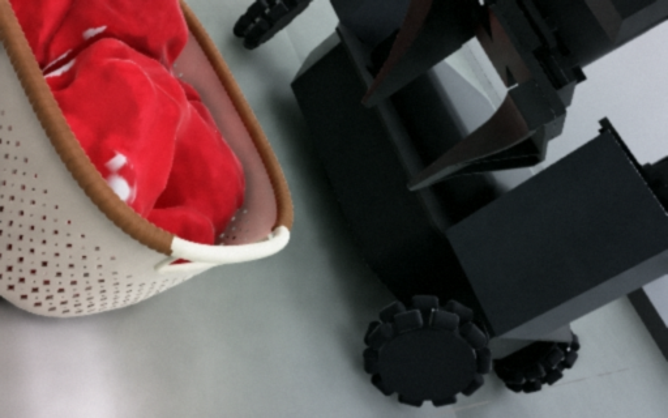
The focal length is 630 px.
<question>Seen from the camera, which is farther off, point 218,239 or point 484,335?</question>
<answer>point 484,335</answer>
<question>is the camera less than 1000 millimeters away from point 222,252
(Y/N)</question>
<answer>Y</answer>
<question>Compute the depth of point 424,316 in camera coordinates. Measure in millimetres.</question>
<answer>729 millimeters</answer>
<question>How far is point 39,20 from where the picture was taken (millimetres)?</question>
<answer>439 millimeters</answer>
